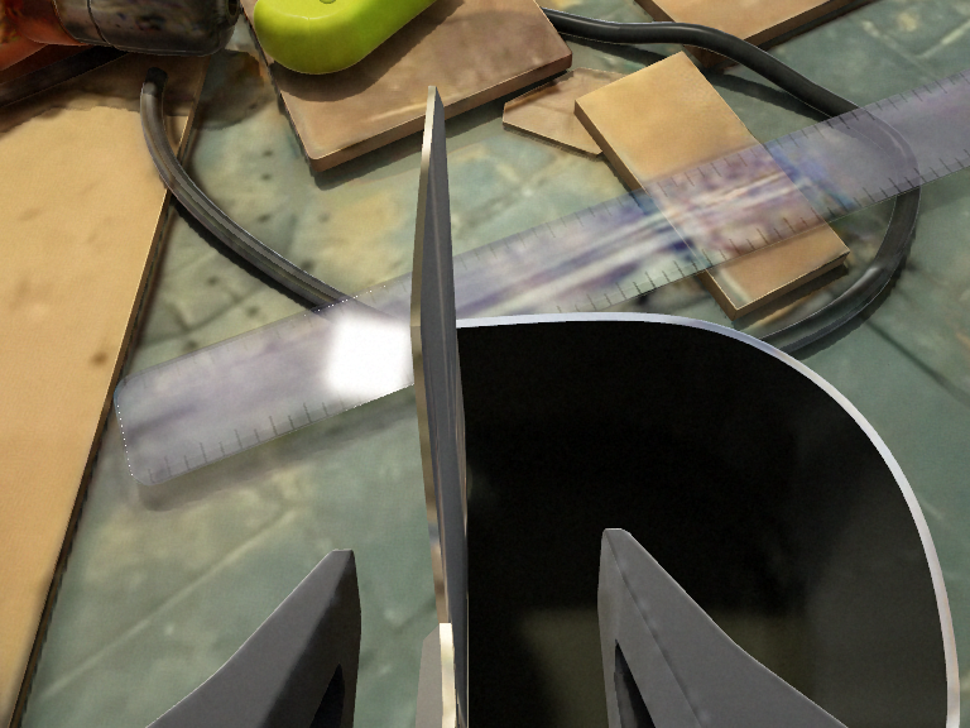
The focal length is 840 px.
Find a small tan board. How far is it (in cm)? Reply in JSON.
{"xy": [686, 109], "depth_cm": 29.1}
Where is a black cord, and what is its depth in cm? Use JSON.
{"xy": [222, 230], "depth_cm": 26.9}
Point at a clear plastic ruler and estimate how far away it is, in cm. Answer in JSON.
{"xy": [610, 231], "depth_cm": 26.5}
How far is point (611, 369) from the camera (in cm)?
19.2
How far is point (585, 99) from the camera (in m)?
0.293
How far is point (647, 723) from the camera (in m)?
0.099
